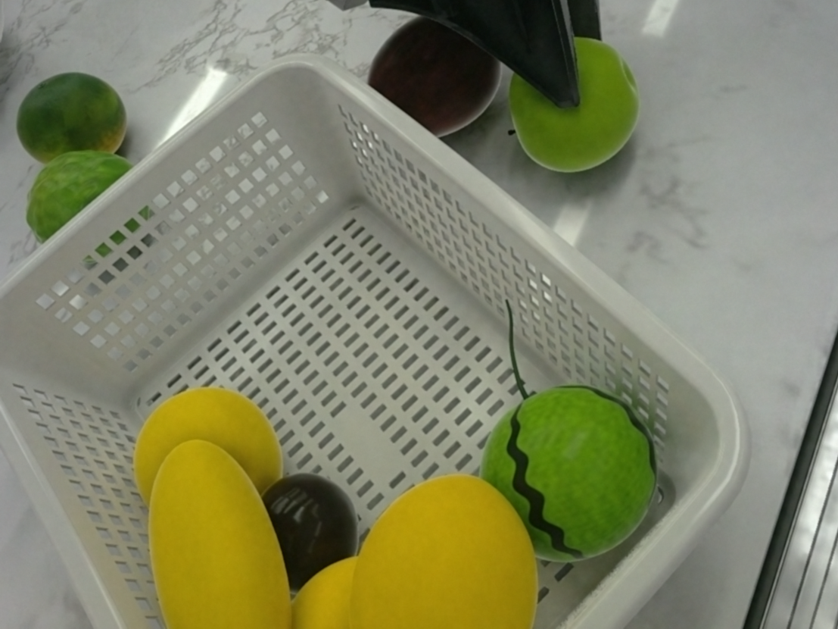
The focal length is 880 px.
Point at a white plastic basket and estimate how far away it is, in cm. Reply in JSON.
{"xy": [700, 462], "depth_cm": 36.0}
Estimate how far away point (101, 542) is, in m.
0.394
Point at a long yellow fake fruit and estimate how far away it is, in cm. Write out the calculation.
Position in the image: (216, 541)
Edges: (149, 546), (274, 530)
Apparent size = sqrt((274 - 149)**2 + (546 - 530)**2) = 126 px
Actual size ~ 5.2 cm
Distance = focal length * actual size / apparent size = 880 * 5.2 / 126 = 36.3 cm
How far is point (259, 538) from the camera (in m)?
0.370
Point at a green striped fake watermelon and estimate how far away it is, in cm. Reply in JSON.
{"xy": [579, 506], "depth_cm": 35.8}
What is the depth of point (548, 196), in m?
0.533
